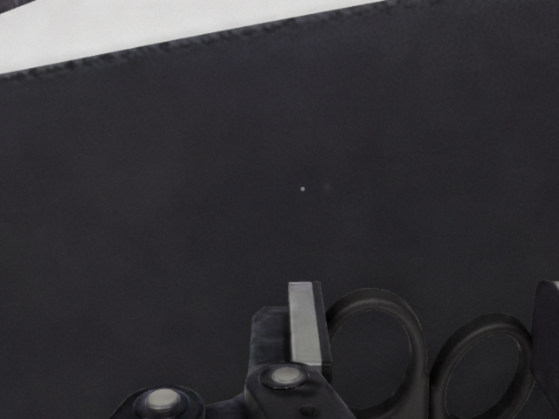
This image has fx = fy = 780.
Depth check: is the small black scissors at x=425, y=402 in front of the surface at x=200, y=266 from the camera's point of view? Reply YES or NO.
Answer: YES.
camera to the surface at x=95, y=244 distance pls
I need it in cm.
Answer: The depth is 22.1 cm.
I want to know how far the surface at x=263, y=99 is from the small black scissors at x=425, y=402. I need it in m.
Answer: Just about 0.092 m.
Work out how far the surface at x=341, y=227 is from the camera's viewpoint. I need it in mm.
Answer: Roughly 218 mm from the viewpoint.
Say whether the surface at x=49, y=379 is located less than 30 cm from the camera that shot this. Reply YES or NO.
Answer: YES.
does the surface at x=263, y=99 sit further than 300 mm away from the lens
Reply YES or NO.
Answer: NO.
